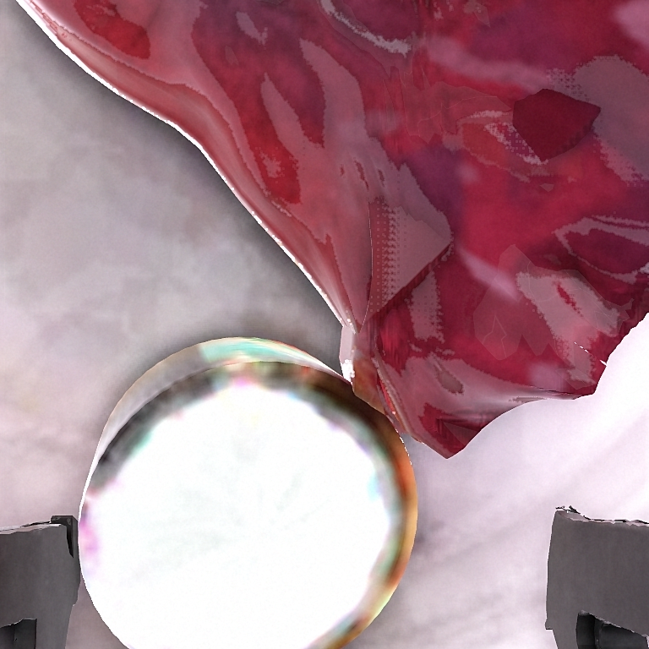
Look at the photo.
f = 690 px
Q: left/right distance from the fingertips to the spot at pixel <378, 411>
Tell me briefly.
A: It's 0.009 meters to the right.
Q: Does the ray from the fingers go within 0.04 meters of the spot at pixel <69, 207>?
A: no
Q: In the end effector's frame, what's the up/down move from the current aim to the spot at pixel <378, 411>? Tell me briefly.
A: Move 0.017 meters up.
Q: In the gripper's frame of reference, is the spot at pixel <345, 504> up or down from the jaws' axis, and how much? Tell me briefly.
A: Move 0.005 meters up.
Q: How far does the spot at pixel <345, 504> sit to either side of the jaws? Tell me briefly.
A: I'd say 0.005 meters to the right.
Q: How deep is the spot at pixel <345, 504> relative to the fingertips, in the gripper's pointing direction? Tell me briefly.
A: Around 0.007 meters to go.
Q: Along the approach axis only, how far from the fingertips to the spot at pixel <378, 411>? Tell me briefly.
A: Approximately 0.011 meters.
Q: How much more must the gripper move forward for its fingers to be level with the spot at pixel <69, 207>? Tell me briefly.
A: Looks like 0.027 meters.
